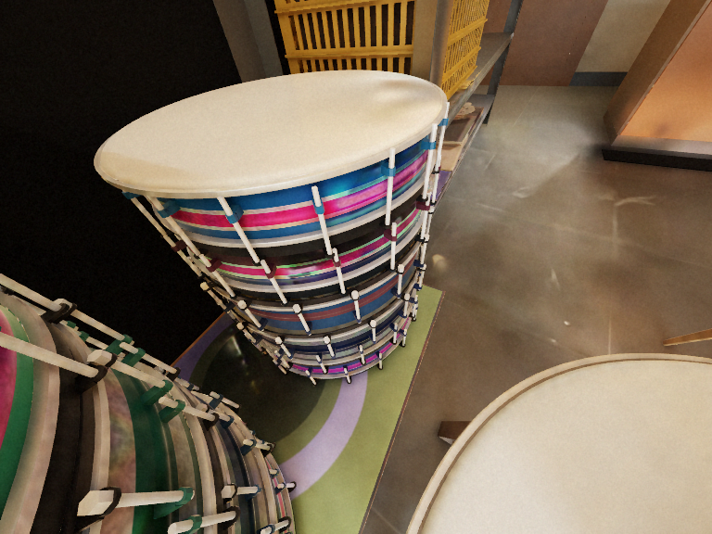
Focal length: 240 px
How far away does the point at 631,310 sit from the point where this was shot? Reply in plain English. The distance from the camera to the point at 631,310 is 72.9 cm.
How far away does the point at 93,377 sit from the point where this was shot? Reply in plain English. The distance from the camera to the point at 93,377 is 15.8 cm.
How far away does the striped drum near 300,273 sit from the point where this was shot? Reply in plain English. The distance from the camera to the striped drum near 300,273 is 30.9 cm.
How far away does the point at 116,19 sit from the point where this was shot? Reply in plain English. The distance from the camera to the point at 116,19 is 38.6 cm.
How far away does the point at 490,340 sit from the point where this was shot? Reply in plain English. The distance from the camera to the point at 490,340 is 70.5 cm.
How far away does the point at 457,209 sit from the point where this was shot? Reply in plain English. The distance from the camera to the point at 457,209 is 113.2 cm.
